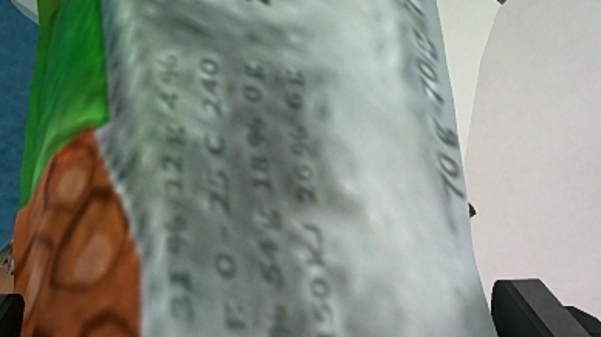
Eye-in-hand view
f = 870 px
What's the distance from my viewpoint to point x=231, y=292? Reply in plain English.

130 mm.

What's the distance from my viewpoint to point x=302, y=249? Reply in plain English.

136 mm.

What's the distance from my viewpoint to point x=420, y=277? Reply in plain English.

143 mm.

